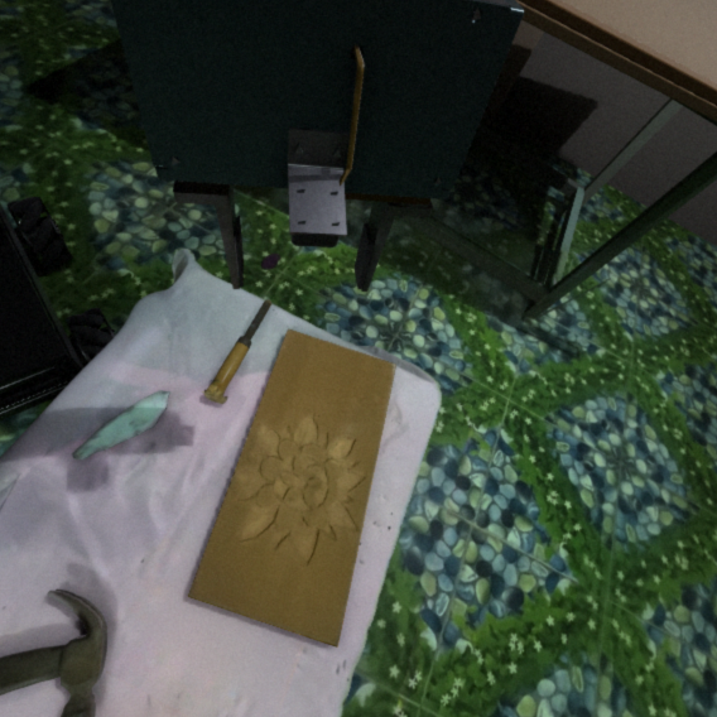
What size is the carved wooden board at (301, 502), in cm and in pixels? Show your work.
True size ≈ 35.9 cm
Edges: (262, 622), (353, 349)
Apparent size = √((353 - 262)² + (622 - 349)²) = 288 px
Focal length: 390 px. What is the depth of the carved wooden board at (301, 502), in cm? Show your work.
Distance from the camera = focal length · true size / apparent size = 390 · 35.9 / 288 = 48.6 cm
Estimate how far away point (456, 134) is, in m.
0.19
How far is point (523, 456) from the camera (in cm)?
115.5
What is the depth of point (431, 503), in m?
1.03
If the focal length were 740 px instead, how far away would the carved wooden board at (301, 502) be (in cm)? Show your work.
Distance from the camera = focal length · true size / apparent size = 740 · 35.9 / 288 = 92.2 cm
